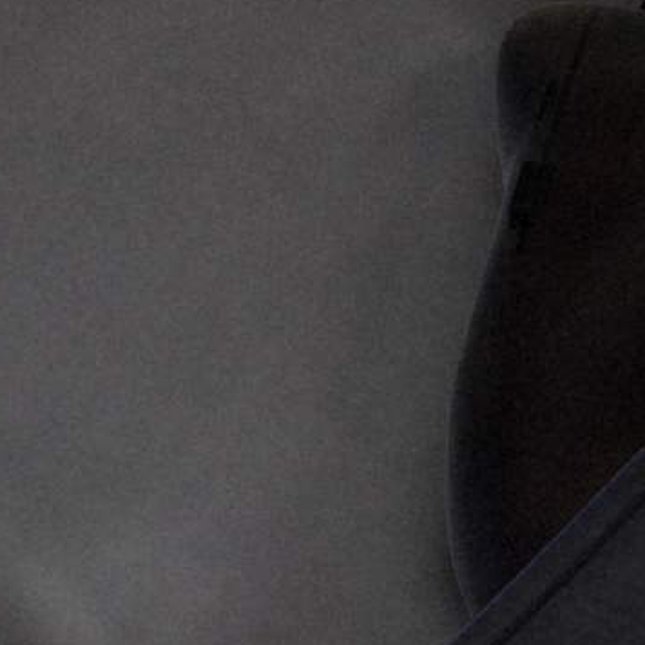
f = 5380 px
1. Estimate depth: point column 122, row 620. (Unit: mm) Format: JSON
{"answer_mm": 755}
2. If I'm looking through this camera, how far away is point column 470, row 544 (mm)? Format: JSON
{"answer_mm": 744}
3. At what distance from the camera does point column 600, row 586 appear (mm)? Format: JSON
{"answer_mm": 630}
